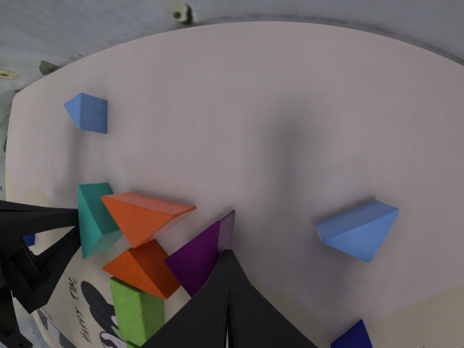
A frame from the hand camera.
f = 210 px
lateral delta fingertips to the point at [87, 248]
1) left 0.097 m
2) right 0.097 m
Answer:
1
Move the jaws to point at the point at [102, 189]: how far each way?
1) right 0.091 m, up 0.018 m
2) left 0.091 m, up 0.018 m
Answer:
2
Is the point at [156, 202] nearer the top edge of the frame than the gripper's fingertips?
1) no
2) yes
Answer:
2
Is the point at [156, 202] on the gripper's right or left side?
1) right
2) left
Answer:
2
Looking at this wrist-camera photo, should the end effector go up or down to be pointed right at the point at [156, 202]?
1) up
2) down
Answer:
1
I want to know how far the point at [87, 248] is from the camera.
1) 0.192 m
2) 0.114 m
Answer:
2
